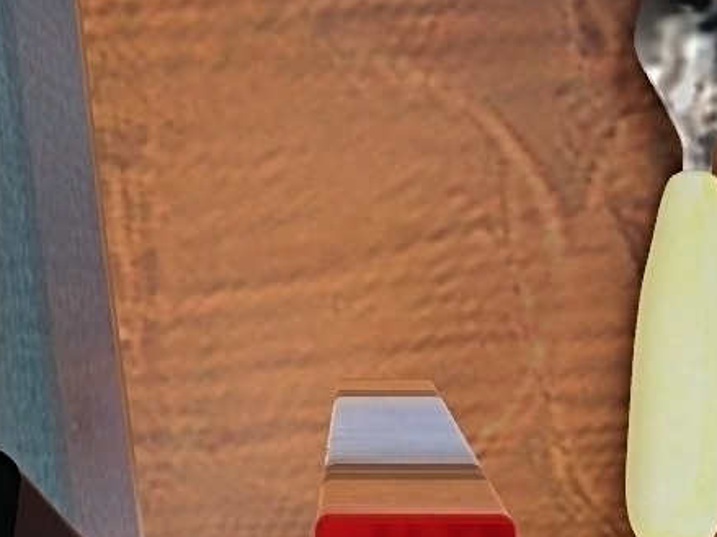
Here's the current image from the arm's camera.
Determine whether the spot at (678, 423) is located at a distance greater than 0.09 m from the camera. yes
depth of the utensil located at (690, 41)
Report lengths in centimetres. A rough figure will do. 18 cm or so.
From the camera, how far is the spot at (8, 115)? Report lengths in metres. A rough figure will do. I'd say 0.30 m.
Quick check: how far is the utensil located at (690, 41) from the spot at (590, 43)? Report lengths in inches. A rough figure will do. 1 in or so.
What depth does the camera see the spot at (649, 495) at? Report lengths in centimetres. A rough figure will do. 18 cm.
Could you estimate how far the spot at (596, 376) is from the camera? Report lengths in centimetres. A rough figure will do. That's 19 cm.
